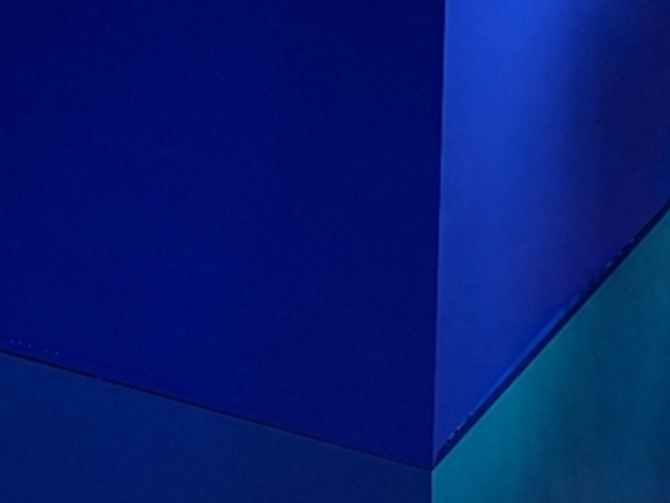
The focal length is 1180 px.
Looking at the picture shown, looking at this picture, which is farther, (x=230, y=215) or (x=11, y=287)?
(x=11, y=287)

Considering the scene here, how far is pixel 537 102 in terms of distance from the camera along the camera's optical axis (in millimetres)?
411

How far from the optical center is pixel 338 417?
1.303 ft

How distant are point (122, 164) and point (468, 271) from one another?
126mm

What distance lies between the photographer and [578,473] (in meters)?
0.536

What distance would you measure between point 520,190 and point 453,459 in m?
0.097

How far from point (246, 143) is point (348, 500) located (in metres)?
0.128

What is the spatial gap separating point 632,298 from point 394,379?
0.233m

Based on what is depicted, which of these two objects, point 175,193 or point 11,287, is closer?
point 175,193

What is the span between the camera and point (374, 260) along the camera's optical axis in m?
0.368

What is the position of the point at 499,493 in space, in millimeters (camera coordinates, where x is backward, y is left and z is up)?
(-446, -62, -92)

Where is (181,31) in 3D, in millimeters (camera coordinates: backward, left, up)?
(-377, 49, 70)

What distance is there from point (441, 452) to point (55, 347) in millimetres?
161

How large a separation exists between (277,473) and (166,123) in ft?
0.423

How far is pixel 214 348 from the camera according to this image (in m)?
0.416

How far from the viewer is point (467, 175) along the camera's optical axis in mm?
364

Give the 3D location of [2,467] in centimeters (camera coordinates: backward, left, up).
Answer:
(-49.9, 13.7, -8.9)

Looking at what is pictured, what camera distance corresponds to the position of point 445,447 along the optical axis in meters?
0.391

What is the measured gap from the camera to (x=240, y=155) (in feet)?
1.252

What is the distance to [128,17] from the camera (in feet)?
1.269
